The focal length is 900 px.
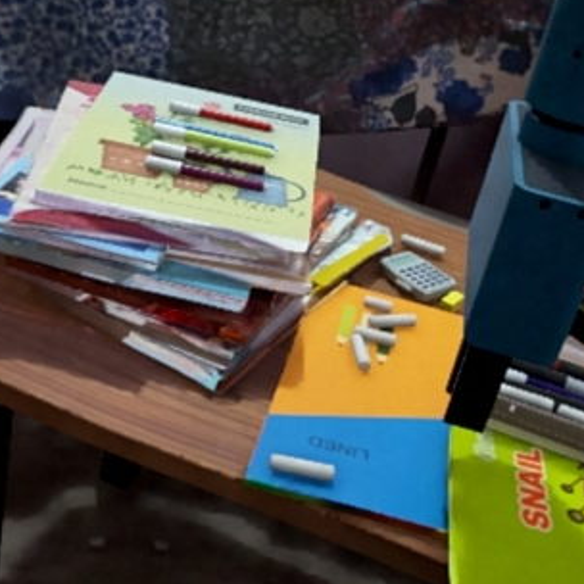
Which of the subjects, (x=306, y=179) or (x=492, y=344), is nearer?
(x=492, y=344)

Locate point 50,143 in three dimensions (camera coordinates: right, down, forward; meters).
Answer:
(-0.171, -0.106, 0.643)

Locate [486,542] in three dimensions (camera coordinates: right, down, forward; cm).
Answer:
(10.5, 13.4, 48.5)

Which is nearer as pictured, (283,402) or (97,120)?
(283,402)

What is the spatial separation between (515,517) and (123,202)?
0.30 metres

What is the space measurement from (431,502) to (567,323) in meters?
0.16

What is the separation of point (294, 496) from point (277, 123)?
13.81 inches

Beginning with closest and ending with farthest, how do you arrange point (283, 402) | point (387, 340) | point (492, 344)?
point (492, 344)
point (283, 402)
point (387, 340)

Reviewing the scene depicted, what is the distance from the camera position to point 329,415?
22.23 inches

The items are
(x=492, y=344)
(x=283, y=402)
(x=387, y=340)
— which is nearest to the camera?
(x=492, y=344)

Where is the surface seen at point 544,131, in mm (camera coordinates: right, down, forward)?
(121, -77, 421)

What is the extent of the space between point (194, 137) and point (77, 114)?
98 mm

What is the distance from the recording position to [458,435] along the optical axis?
22.01 inches

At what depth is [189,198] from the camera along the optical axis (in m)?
0.59

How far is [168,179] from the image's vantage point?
613 mm

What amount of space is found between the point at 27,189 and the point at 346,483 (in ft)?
0.89

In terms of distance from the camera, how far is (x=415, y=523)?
19.68 inches

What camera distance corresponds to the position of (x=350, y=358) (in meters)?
0.62

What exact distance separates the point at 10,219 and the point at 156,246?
9.0 centimetres

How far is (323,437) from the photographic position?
1.792ft

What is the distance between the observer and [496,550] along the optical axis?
48.2cm

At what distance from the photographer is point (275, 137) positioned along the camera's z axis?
28.36 inches
